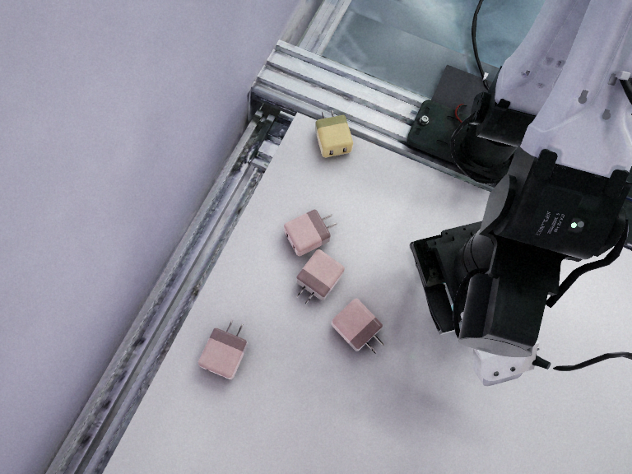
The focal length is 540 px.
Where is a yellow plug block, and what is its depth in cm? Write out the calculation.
Pixel: (330, 137)
Endpoints: (329, 117), (339, 154)
Size in pixels = √((339 − 329)² + (154 − 117)²) = 38 px
Physical size ≈ 4.9 cm
Depth = focal length × physical size / size in pixels = 540 × 4.9 / 38 = 69.6 cm
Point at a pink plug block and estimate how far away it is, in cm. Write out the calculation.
Pixel: (218, 350)
Endpoints: (208, 339), (243, 355)
Size in pixels = √((243 − 208)² + (355 − 339)²) = 38 px
Physical size ≈ 4.3 cm
Depth = focal length × physical size / size in pixels = 540 × 4.3 / 38 = 61.1 cm
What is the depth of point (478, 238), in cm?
47.2
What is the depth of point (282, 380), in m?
0.614
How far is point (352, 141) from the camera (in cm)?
69.2
